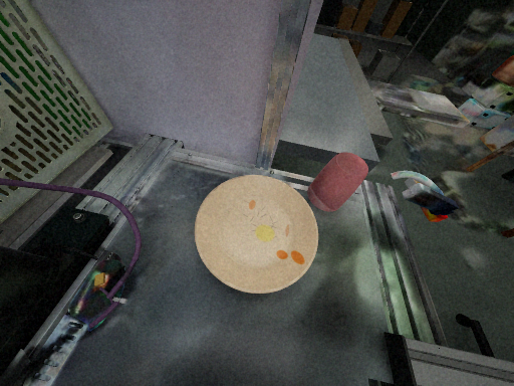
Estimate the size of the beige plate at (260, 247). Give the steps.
Physical span: about 19.4 cm
Edge pixels: (194, 234), (318, 234)
Span in the image = 318 - 194 = 124 px
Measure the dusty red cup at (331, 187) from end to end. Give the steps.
Physical span: about 11.4 cm
Edge pixels: (316, 205), (359, 156)
Span in the image = sqrt((359 - 316)^2 + (205 - 156)^2) = 65 px
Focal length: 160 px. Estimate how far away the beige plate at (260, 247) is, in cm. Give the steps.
Depth = focal length * physical span / span in the image = 160 * 19.4 / 124 = 25.0 cm
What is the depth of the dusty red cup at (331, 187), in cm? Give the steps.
Depth = focal length * physical span / span in the image = 160 * 11.4 / 65 = 28.1 cm
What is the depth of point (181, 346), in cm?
20.0
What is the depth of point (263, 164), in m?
0.370
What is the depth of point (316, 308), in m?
0.238
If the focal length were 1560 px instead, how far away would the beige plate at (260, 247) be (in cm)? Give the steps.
Depth = focal length * physical span / span in the image = 1560 * 19.4 / 124 = 244.1 cm
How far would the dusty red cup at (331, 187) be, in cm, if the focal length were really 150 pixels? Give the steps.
Depth = focal length * physical span / span in the image = 150 * 11.4 / 65 = 26.3 cm
